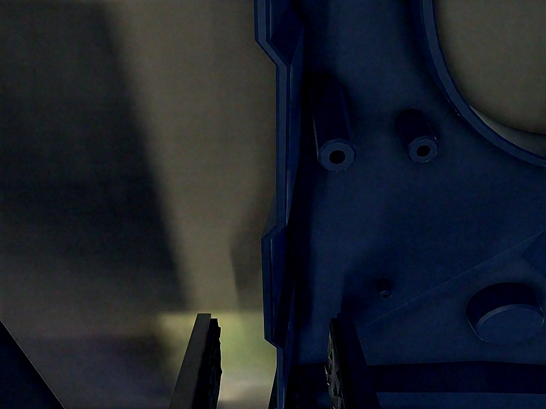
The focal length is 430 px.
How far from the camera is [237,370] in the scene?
191 mm

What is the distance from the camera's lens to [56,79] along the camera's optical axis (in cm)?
10.8

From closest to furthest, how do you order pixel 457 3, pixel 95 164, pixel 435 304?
pixel 457 3 < pixel 95 164 < pixel 435 304

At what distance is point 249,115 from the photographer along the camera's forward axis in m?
0.113

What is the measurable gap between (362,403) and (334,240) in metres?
0.046

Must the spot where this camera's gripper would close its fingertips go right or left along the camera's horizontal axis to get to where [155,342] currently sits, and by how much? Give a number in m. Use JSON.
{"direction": "left", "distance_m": 0.049}

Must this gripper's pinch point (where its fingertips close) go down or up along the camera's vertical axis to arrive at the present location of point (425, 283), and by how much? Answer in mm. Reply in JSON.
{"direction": "up", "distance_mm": 18}

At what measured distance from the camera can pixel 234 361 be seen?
0.186 metres

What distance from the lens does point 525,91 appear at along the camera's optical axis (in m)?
0.107

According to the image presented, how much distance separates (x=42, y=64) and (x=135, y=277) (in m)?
0.078

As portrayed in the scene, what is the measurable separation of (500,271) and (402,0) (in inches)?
3.78

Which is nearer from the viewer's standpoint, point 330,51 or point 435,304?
point 330,51

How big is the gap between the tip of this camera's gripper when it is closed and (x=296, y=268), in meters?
0.025

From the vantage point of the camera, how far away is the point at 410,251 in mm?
131

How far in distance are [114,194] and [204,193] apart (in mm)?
27

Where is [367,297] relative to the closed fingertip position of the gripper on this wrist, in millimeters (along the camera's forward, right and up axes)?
(9, 31, 13)

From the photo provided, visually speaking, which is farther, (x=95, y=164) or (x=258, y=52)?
(x=95, y=164)

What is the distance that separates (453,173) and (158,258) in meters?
0.097

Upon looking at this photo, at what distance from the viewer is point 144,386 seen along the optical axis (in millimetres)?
201

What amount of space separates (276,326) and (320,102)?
0.062 meters

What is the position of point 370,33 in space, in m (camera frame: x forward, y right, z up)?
(0.094, 0.021, 0.037)

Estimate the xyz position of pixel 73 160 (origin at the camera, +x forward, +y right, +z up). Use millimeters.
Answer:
(123, -57, 13)

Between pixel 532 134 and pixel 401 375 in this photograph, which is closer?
pixel 532 134

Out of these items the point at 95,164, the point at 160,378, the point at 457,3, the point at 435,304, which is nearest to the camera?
the point at 457,3

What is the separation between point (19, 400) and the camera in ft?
0.620

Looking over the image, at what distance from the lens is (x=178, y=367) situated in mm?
190

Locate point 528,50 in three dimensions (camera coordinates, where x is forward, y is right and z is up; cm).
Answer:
(10.1, 6.0, 3.6)
